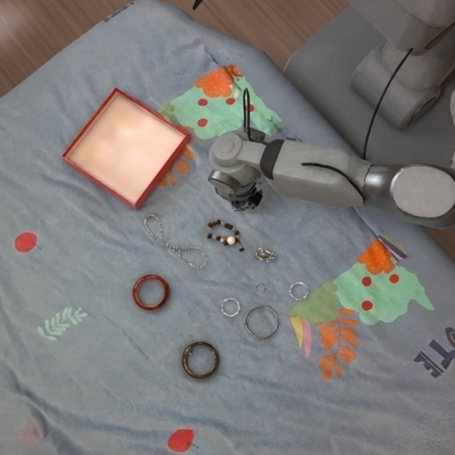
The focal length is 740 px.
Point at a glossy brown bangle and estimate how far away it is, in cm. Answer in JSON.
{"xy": [187, 349], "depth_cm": 154.6}
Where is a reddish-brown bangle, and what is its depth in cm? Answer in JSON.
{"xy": [166, 291], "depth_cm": 157.9}
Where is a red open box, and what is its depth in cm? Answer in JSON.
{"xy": [118, 141], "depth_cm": 169.6}
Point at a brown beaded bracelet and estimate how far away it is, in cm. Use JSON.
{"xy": [230, 239], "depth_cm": 161.3}
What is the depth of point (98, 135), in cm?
170.0
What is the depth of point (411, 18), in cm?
131.4
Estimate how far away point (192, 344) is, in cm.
155.0
